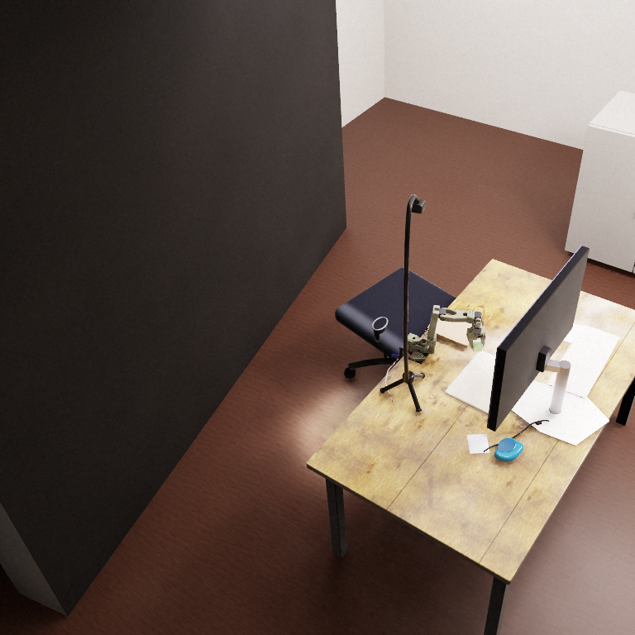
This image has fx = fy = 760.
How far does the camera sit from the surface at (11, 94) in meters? Approximately 2.12 m.
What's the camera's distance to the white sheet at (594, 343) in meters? Approximately 3.07 m.
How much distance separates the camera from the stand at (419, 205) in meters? Approximately 2.47 m.
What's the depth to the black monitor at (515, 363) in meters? Approximately 2.46 m.
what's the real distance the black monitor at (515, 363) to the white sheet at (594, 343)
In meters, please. Approximately 0.78 m.
